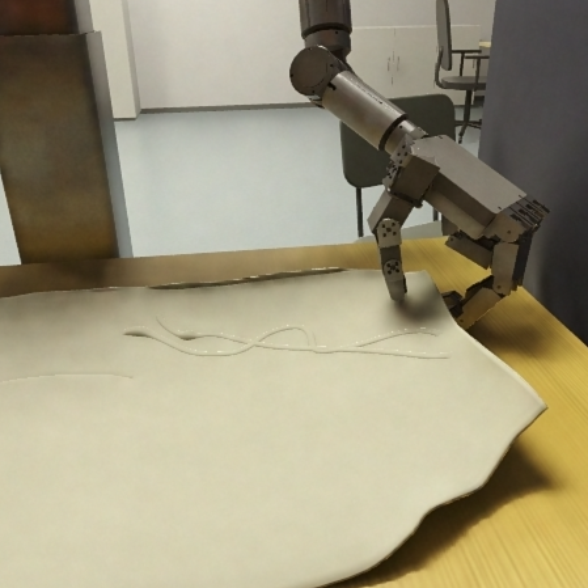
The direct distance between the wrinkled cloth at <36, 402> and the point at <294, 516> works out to 0.265 meters.
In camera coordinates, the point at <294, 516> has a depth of 0.398 meters.
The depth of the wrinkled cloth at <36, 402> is 0.518 meters.
